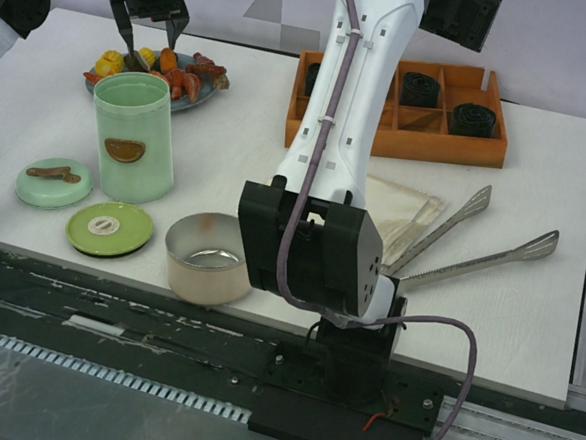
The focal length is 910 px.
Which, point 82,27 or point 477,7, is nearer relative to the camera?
point 477,7

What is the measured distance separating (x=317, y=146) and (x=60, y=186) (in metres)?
0.747

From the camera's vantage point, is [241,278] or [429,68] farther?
[429,68]

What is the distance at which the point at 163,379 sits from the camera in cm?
102.5

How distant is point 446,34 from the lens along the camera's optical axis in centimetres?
85.8

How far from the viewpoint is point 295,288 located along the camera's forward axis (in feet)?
2.277

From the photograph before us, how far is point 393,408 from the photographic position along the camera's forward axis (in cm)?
98.3

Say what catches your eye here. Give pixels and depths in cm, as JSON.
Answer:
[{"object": "light green lid", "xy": [47, 188], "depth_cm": 129.0}, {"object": "dark rolled cloth", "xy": [473, 115], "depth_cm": 143.6}, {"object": "light green cylindrical container", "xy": [132, 173], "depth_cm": 127.9}, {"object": "green round lid", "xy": [110, 230], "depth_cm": 123.3}]

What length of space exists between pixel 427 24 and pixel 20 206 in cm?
69.1

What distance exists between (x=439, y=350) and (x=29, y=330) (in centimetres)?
49.1

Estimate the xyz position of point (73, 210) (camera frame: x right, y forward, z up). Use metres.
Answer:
(-0.312, 1.287, 0.013)

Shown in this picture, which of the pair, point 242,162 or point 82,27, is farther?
point 82,27

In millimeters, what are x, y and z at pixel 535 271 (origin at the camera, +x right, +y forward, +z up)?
(330, 1229, -70)

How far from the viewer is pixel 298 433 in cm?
95.5

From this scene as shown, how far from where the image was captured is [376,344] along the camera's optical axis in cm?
96.1

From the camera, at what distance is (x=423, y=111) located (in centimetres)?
149.7

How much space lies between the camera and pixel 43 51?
169.0 centimetres

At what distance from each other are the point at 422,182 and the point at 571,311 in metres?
0.330
